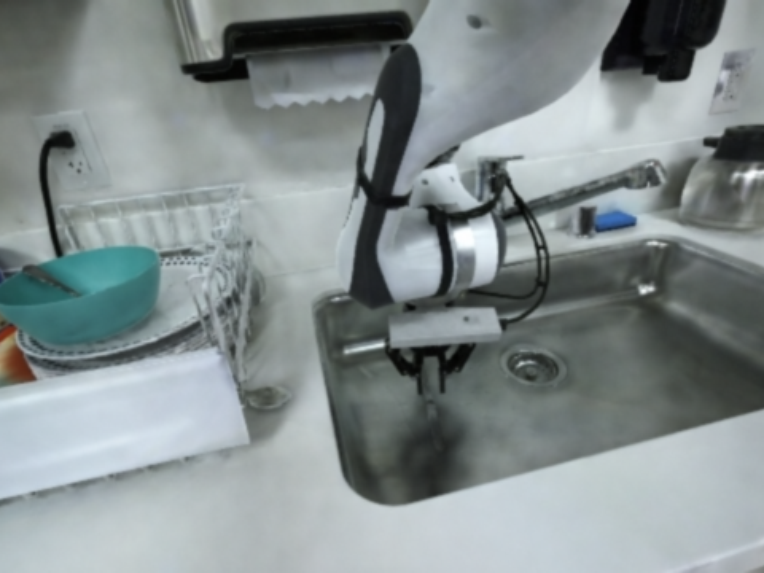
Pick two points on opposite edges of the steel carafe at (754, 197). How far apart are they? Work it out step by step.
True size ≈ 16.9 cm
Edge pixels: (754, 140), (754, 233)
Size in the image = 233 - 140 = 93 px
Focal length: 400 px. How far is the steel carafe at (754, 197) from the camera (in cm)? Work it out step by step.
Distance = focal length × true size / size in the image = 400 × 16.9 / 93 = 72.7 cm
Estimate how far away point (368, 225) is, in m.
0.341
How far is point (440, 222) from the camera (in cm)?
38.8
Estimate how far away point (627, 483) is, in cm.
34.7
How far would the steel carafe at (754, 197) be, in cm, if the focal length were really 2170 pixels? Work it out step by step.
Distance = focal length × true size / size in the image = 2170 × 16.9 / 93 = 394.3 cm
